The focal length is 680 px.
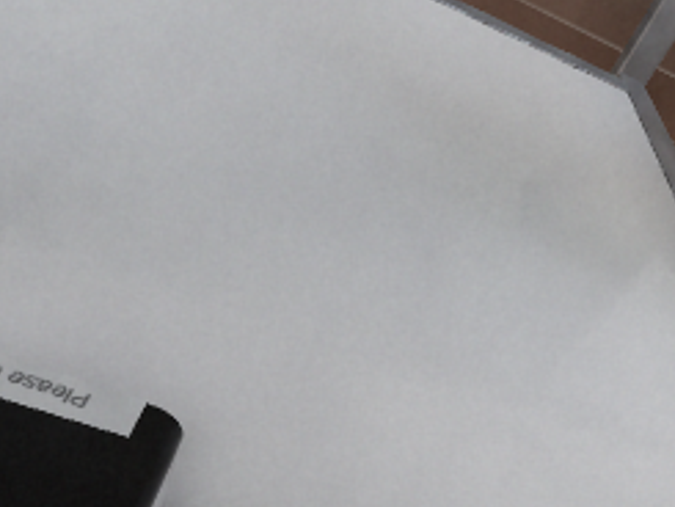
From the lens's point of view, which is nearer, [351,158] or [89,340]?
[89,340]

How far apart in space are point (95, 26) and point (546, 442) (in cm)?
33.4

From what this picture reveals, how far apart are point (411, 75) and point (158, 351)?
13.96 inches

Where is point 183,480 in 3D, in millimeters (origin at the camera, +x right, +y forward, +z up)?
(-46, 211, -70)

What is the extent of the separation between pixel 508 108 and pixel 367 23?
0.137 m

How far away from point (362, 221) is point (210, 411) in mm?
151

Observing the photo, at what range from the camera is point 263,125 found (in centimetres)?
39.7

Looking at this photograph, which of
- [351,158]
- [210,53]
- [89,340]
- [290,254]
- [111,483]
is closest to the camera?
[111,483]

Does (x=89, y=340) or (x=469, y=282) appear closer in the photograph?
(x=89, y=340)

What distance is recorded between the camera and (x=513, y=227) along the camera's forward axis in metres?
0.406

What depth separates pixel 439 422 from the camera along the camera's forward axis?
0.859 ft

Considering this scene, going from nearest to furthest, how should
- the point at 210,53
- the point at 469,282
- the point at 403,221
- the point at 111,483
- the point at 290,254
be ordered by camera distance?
the point at 111,483, the point at 290,254, the point at 469,282, the point at 403,221, the point at 210,53

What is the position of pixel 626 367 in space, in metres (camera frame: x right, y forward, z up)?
(0.151, 0.332, -0.059)

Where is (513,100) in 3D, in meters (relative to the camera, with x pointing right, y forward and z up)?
(0.152, 0.576, 0.129)

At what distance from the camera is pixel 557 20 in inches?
33.85

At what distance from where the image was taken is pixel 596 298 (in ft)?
1.229

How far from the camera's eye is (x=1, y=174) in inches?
11.61

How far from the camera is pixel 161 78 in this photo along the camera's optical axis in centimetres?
39.8

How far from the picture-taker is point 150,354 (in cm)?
24.6

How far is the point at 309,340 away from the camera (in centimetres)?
27.6

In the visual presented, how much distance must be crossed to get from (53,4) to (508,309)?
0.305m

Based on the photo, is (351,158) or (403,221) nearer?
(403,221)

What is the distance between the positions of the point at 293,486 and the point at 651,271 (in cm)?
30.8
